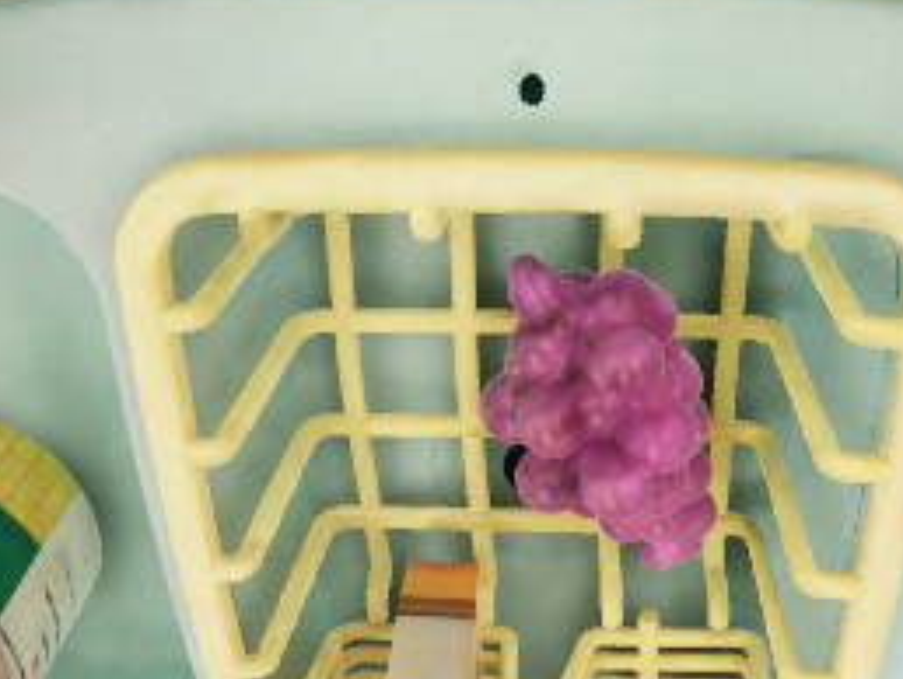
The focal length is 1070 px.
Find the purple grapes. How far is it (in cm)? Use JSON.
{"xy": [614, 460], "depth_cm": 18.6}
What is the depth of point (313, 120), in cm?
14.4
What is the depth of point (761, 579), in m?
0.22
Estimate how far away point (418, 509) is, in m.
0.24
